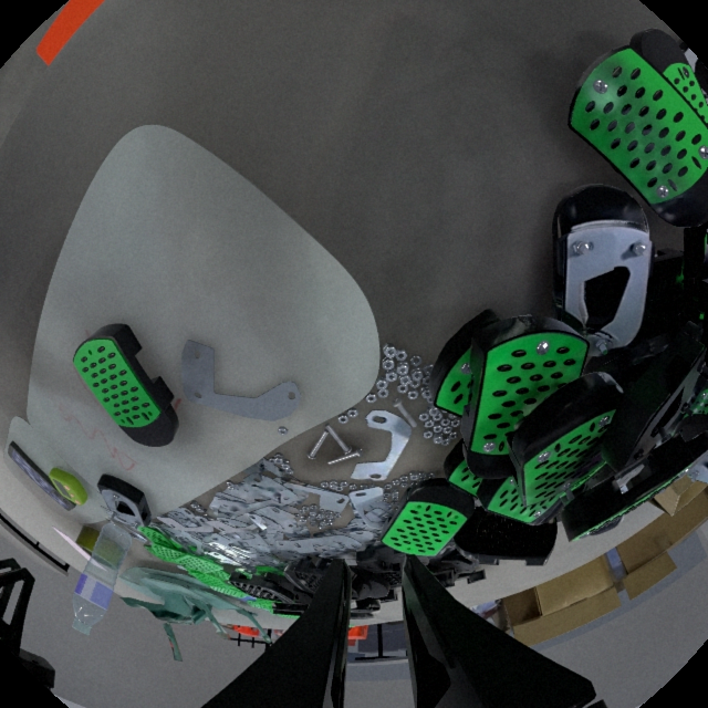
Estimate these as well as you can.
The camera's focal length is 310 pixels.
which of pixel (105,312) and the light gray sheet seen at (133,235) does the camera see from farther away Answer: pixel (105,312)
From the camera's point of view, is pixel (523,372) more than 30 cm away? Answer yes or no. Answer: No.
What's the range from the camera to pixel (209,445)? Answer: Roughly 24.3 cm from the viewpoint.
